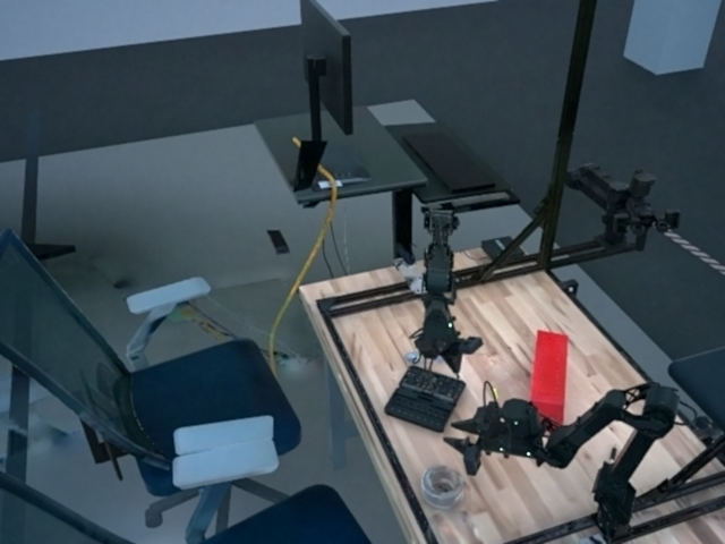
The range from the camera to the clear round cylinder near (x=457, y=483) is 1.63 metres.
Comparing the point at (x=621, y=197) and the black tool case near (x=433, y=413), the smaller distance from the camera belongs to the black tool case near (x=433, y=413).
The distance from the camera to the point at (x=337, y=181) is 2.45 metres.
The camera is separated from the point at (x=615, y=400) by 1.35 metres.
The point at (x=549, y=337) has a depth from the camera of 1.92 metres.
